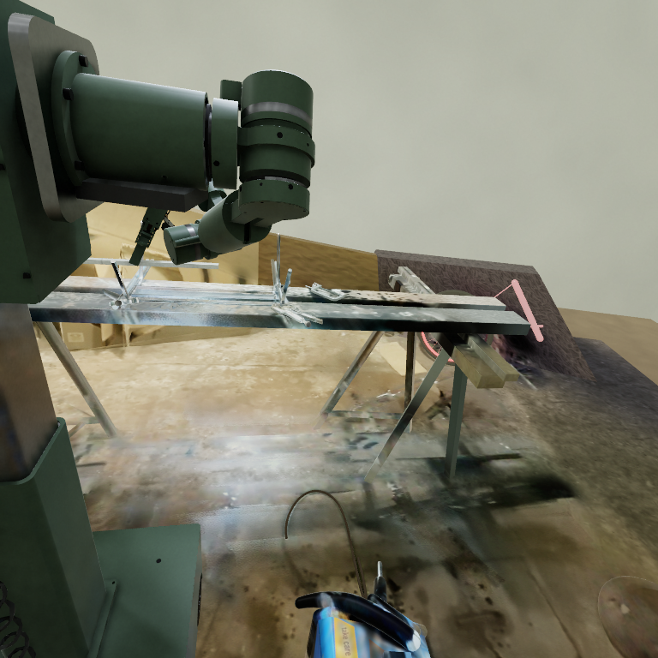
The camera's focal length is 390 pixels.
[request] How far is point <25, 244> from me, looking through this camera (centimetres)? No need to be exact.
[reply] Approx. 40 cm.
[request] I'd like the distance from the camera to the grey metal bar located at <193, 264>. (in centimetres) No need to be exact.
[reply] Approx. 106 cm.
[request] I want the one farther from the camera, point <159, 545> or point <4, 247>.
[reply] Point <159, 545>.
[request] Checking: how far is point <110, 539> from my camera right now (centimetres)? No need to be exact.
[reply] Approx. 105 cm.
